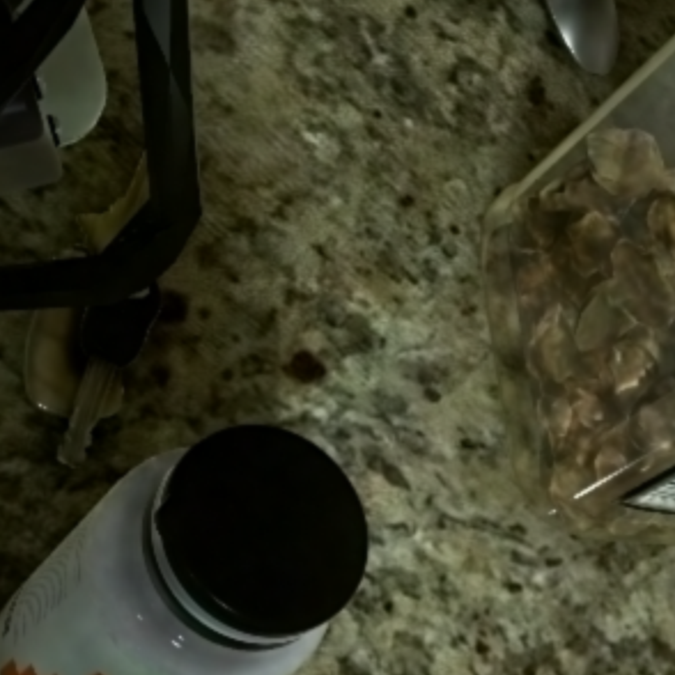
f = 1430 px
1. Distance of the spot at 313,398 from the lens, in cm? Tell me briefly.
40.2 centimeters.
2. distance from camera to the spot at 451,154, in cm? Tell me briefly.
Around 46.9 centimeters.
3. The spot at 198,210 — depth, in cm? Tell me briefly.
That's 12.4 centimeters.
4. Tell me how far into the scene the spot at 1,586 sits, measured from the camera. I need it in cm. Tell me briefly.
Roughly 33.8 centimeters.
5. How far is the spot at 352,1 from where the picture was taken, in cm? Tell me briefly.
47.9 centimeters from the camera.
